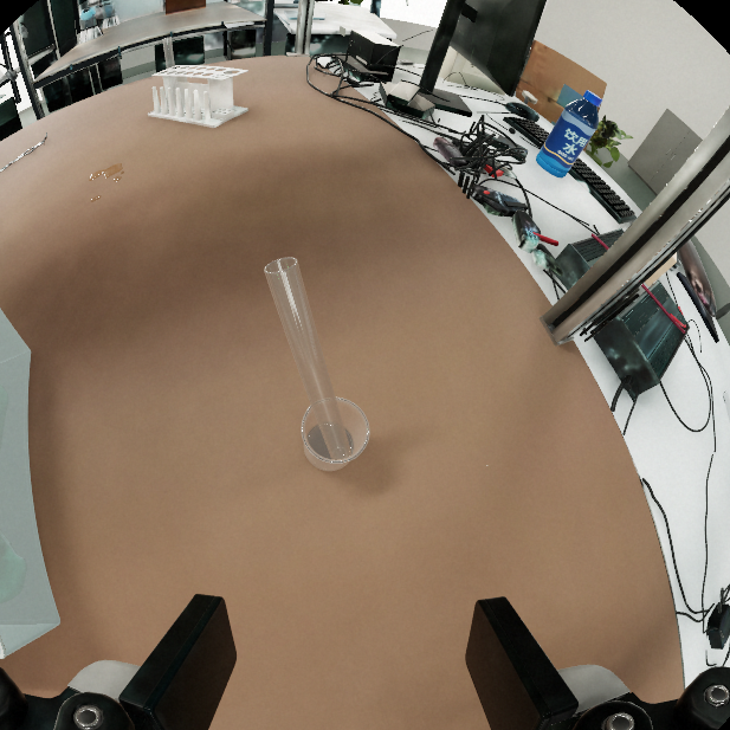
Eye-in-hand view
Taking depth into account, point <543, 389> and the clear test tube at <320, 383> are 282 mm apart.
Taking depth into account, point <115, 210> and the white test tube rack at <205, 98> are 287 mm apart.
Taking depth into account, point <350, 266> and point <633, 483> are 456 mm apart.
